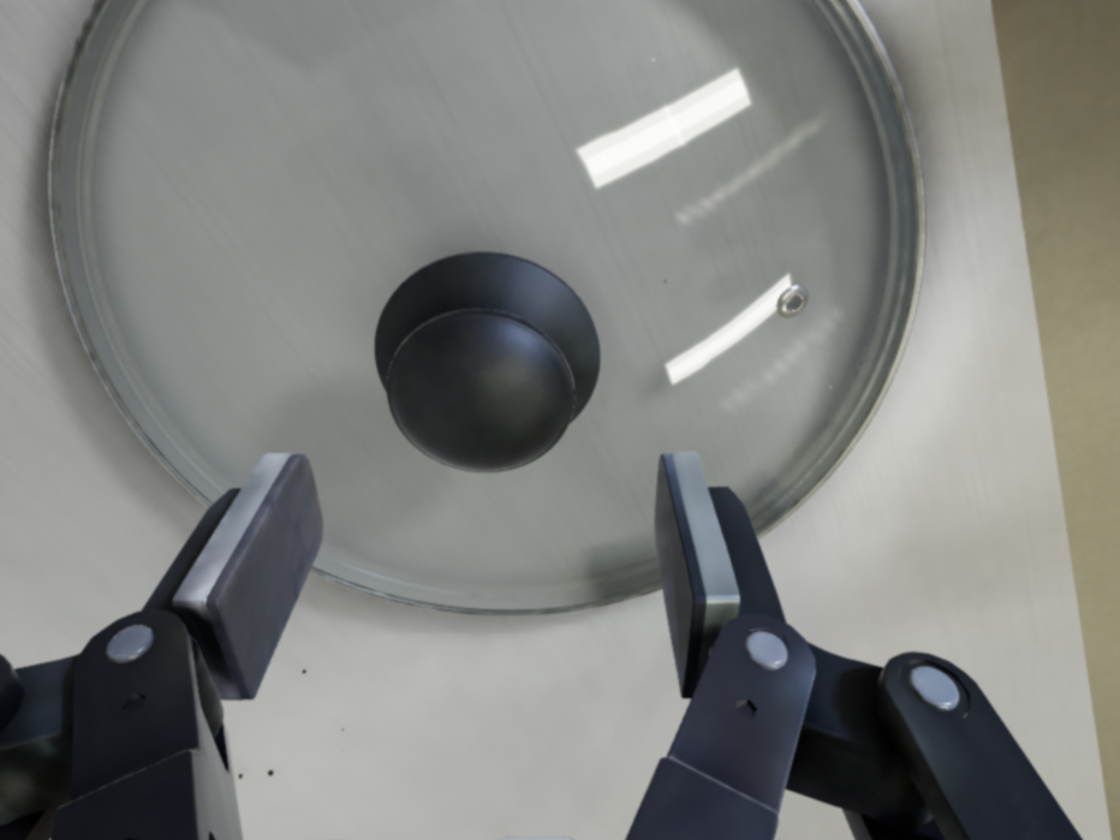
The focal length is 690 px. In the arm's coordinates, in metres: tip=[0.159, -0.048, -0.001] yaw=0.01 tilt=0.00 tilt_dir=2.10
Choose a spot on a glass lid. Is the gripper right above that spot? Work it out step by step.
Glass lid: at (553, 47)
Spot straight below the gripper: (499, 397)
Error right in the image ~ 0.013 m
Error up in the image ~ 0.070 m
Image right, in the arm's axes = (cos(yaw), sin(yaw)) = (cos(0.01), sin(0.01)) = (1.000, 0.010)
Image up, in the arm's axes = (-sin(yaw), cos(yaw)) = (-0.010, 1.000)
Move = error right * image right + error up * image up = 0.013 * (1.000, 0.010) + 0.070 * (-0.010, 1.000) = (0.012, 0.070) m
Goal = tip + move = (0.159, -0.048) + (0.012, 0.070) = (0.171, 0.022) m
Length of the move = sqrt(0.012**2 + 0.070**2) = 0.071 m
Lined up (within 0.02 m)? 0.071 >= 0.02, so no
